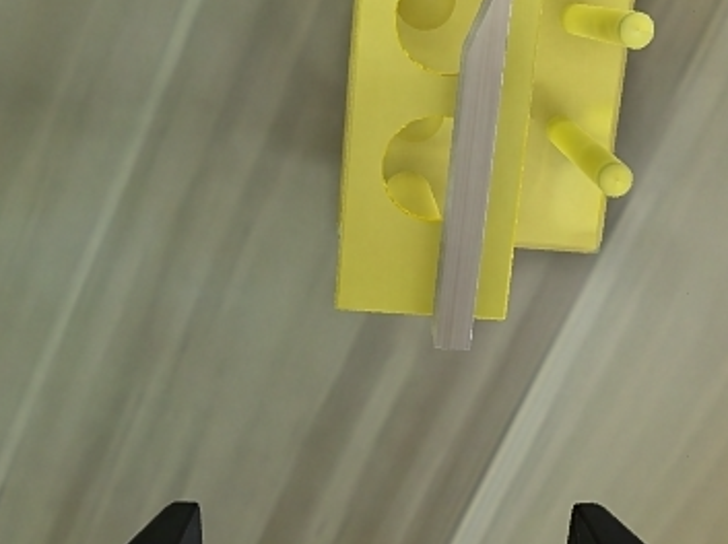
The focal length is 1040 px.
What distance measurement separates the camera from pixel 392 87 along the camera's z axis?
217mm

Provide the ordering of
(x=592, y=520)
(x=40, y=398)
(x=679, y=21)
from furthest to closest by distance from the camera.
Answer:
(x=40, y=398) > (x=679, y=21) > (x=592, y=520)

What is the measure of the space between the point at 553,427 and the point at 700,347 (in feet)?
0.18

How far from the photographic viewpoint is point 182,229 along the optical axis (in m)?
0.32

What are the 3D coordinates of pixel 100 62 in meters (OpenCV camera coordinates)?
(-0.074, -0.060, 0.301)

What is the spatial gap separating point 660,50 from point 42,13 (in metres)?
0.18

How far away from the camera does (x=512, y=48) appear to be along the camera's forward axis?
215 millimetres

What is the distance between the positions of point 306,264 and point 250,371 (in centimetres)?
3.9

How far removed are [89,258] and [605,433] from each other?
171mm

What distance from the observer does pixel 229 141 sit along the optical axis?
1.009 ft

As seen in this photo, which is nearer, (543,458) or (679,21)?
(679,21)

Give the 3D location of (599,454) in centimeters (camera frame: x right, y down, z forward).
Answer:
(7.8, 6.0, 33.9)

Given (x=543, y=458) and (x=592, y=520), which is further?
(x=543, y=458)

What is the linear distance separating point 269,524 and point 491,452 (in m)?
0.08

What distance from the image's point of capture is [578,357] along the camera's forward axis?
1.079 ft

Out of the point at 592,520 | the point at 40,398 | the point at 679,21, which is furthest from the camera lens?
the point at 40,398

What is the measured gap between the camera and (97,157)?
30.8 centimetres

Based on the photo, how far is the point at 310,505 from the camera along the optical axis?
0.34m

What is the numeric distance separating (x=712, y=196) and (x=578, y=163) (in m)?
0.08

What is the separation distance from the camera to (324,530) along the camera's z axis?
345 millimetres

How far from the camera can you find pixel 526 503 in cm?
34.4

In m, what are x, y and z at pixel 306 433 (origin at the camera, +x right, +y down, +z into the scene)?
(-0.018, 0.051, 0.335)
